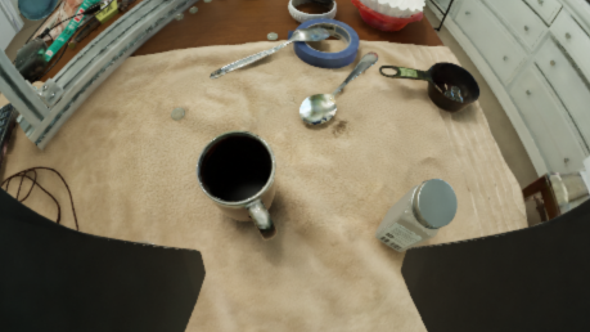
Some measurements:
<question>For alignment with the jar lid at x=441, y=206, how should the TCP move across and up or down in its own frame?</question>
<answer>12.1 cm right, then 4.9 cm down.</answer>
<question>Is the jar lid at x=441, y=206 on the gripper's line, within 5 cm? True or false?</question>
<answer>False.</answer>
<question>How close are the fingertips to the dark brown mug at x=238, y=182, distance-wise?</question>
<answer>24.3 cm.</answer>
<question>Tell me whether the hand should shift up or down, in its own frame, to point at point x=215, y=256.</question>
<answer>Down.</answer>
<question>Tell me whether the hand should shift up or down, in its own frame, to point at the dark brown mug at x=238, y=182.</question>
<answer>Down.</answer>
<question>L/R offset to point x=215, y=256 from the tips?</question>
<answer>8.9 cm left.</answer>
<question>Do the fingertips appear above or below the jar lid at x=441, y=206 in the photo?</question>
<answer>Below.</answer>
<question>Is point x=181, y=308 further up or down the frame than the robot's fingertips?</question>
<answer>Down.</answer>
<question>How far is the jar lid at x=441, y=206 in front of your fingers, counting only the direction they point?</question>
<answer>10.9 cm.</answer>
